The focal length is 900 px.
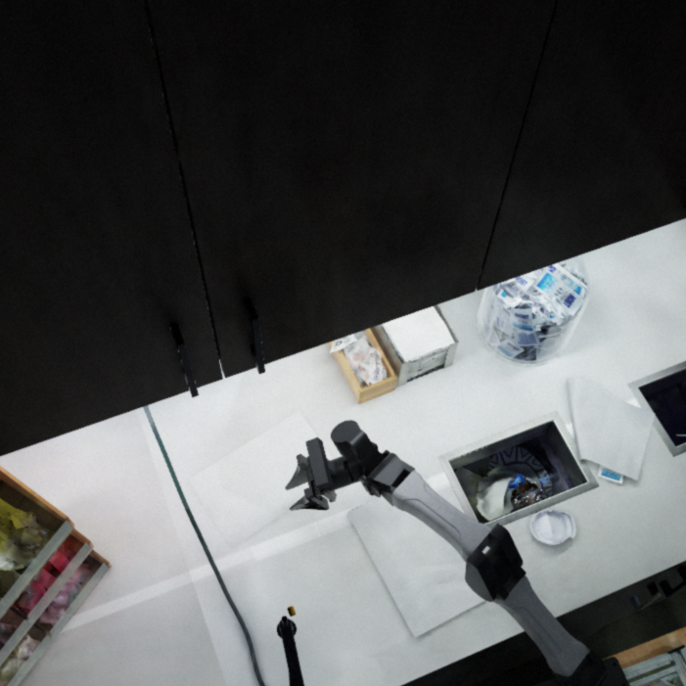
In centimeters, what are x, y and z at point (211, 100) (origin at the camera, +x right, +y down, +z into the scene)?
(-12.5, -23.2, 86.1)

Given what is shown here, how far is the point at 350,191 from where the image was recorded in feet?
3.52

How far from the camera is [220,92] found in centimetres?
85.7

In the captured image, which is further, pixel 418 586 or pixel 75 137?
pixel 418 586

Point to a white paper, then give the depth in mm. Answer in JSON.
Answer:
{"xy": [615, 440], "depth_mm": 1956}

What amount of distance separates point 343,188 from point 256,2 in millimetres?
309

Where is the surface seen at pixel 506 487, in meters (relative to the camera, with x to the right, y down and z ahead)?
(0.370, 0.328, 2.053)

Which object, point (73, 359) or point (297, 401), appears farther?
point (297, 401)

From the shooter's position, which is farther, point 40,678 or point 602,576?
point 602,576

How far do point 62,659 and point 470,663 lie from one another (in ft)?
2.83

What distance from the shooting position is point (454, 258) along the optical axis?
1.31 m

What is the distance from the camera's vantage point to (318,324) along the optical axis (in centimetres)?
131.4

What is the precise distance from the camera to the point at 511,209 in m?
1.25

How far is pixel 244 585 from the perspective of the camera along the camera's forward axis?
1796 mm

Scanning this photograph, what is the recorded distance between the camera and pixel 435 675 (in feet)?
6.29

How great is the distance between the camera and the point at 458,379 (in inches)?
79.85

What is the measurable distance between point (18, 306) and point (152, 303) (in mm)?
163

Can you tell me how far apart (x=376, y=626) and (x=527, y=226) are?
2.865 feet
